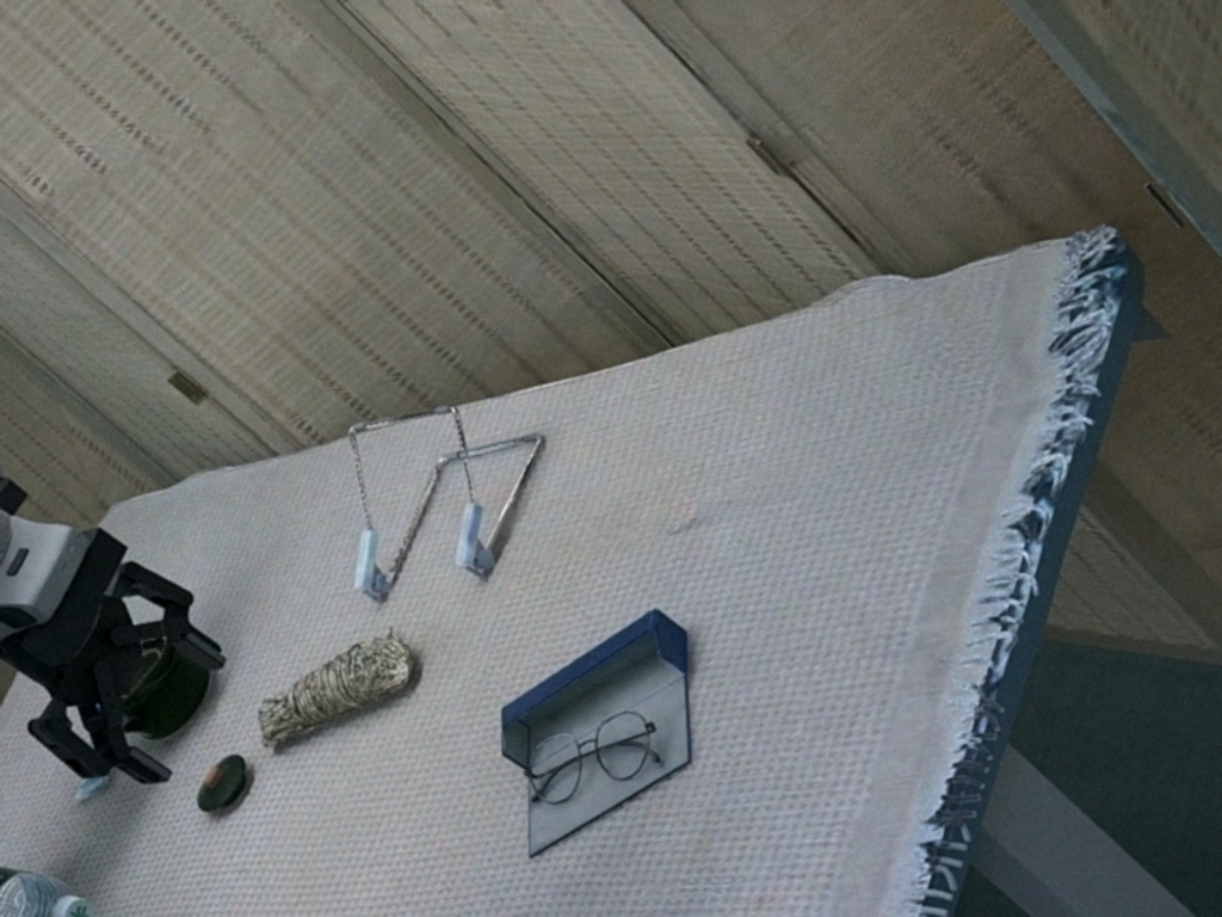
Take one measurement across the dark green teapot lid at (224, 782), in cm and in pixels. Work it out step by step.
True size: about 5.9 cm
Edge pixels: (205, 811), (242, 757)
Apparent size = sqrt((242 - 205)^2 + (811 - 757)^2) = 65 px
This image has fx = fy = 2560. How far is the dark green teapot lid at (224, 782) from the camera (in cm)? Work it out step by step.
Depth = focal length * true size / apparent size = 2560 * 5.9 / 65 = 232.4 cm
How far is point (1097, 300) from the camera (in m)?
1.931
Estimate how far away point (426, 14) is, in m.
2.332
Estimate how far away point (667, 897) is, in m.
1.839
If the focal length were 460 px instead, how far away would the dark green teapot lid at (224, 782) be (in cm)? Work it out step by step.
Depth = focal length * true size / apparent size = 460 * 5.9 / 65 = 41.8 cm
